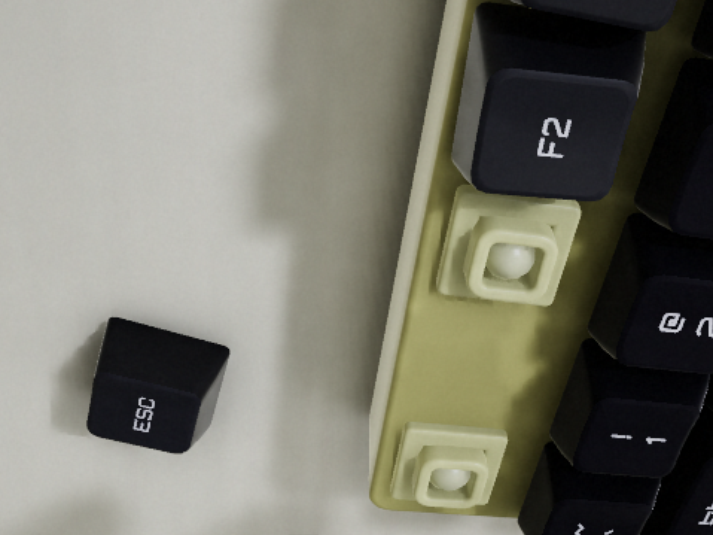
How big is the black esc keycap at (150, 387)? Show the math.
True span ≈ 1.9 cm
Opposite edges: (95, 373), (215, 405)
Span in pixels = √((215 − 95)² + (405 − 373)²) = 124 px
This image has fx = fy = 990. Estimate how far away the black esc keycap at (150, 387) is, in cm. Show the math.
Depth = focal length × true span / span in pixels = 990 × 1.9 / 124 = 15.2 cm
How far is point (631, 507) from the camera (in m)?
0.14
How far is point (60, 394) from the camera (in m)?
0.16
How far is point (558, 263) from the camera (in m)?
0.12
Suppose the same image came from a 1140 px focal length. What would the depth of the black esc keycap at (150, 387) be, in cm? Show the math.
Depth = focal length × true span / span in pixels = 1140 × 1.9 / 124 = 17.5 cm
